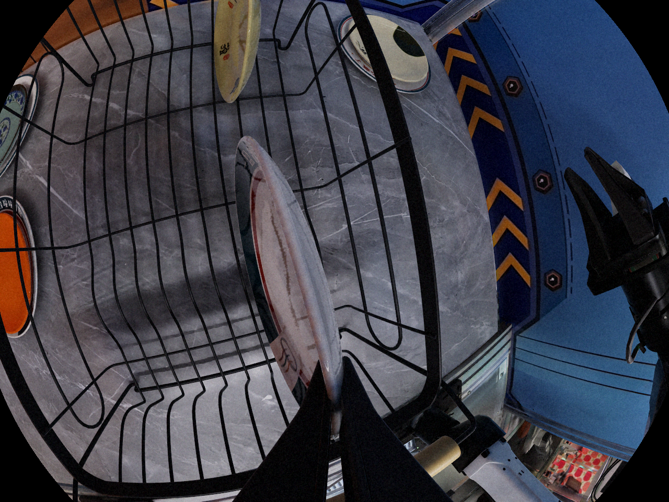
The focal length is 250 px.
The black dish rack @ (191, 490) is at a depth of nine centimetres.
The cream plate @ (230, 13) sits seventeen centimetres from the camera.
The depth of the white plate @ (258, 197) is sixteen centimetres.
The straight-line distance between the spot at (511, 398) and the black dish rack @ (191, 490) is seventy-seven centimetres.
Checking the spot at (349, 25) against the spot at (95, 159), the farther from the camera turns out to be the spot at (349, 25).
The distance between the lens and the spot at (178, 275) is twenty-three centimetres.
